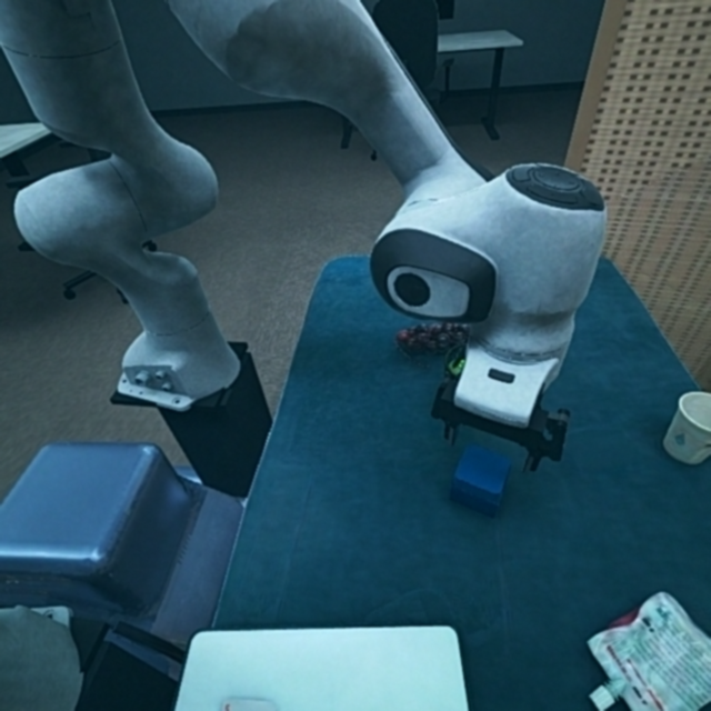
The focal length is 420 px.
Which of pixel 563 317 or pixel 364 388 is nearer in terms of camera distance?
pixel 563 317

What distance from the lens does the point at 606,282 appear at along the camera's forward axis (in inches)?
36.87

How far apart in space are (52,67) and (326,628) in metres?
0.64

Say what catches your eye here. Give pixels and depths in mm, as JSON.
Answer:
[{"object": "blue block", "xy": [466, 490], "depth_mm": 556}]

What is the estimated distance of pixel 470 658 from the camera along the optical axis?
456mm

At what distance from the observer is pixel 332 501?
601mm

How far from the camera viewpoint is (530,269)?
0.31m

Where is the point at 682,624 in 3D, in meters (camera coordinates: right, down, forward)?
(0.333, 0.274, 0.432)

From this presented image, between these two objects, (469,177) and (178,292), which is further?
(178,292)

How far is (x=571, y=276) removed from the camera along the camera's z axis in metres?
0.31

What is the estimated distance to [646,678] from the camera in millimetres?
411

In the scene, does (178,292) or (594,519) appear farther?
(178,292)

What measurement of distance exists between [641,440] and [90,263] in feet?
2.69

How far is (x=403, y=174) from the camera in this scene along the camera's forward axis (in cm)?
42.1

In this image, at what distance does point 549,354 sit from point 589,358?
0.49 meters

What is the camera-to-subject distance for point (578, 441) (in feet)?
2.11

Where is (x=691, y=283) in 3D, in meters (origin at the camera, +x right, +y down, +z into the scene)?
(0.793, -0.169, 1.002)

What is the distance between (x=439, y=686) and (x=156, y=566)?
0.45 metres
